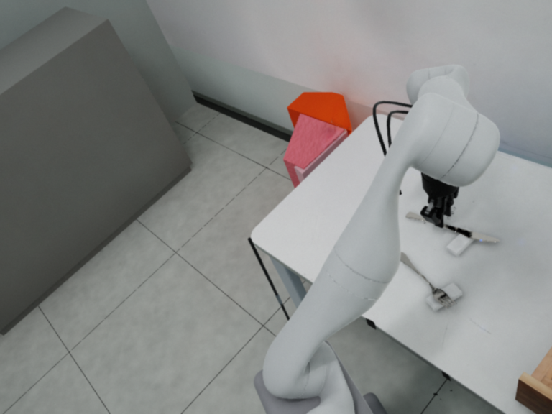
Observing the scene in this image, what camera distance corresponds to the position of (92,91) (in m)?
1.919

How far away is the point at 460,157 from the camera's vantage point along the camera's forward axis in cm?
55.6

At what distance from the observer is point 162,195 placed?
238.2 centimetres

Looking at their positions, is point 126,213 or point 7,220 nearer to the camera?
point 7,220

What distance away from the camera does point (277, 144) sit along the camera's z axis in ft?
7.830

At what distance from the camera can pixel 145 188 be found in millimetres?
2286

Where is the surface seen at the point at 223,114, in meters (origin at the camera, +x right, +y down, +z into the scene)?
(-0.302, -0.527, 2.702)

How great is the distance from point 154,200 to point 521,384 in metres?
1.892

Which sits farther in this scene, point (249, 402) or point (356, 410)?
point (249, 402)

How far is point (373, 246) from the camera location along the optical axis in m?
0.620

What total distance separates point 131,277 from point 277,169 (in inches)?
32.75

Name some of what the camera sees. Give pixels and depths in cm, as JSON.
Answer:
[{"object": "silver fork", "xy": [436, 294], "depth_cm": 104.4}, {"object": "silver knife", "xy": [482, 238], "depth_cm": 109.6}]

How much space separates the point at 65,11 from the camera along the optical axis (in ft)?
6.789

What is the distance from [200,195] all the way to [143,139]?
1.237 feet

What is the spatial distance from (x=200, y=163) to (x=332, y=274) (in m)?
1.897

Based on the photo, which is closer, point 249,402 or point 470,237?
point 470,237

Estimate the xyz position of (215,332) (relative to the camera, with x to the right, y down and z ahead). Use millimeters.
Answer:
(-225, 470, 1774)

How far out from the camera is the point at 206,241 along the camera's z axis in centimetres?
209.4
